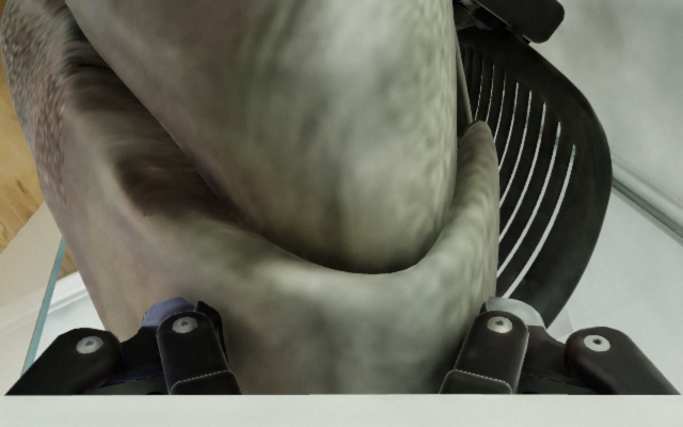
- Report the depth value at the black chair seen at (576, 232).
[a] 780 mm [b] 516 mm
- a
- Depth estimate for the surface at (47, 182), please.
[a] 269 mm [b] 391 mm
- a
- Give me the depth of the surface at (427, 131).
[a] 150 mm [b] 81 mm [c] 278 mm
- a
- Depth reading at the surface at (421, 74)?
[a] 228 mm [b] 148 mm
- b
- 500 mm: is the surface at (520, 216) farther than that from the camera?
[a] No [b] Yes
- b
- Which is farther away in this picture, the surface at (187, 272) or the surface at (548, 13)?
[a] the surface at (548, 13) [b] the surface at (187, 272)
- a
